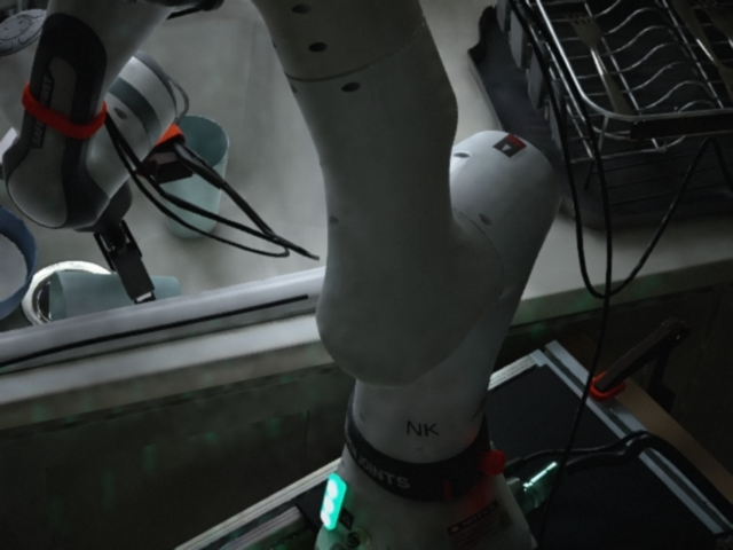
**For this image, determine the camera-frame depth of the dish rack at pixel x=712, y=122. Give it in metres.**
About 1.87m.

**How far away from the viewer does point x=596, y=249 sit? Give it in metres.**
About 1.88m.

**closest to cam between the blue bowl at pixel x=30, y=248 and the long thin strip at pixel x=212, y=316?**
The long thin strip.

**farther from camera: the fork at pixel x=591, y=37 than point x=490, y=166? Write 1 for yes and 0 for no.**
1

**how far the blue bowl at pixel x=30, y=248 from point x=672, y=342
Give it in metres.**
About 0.70m.

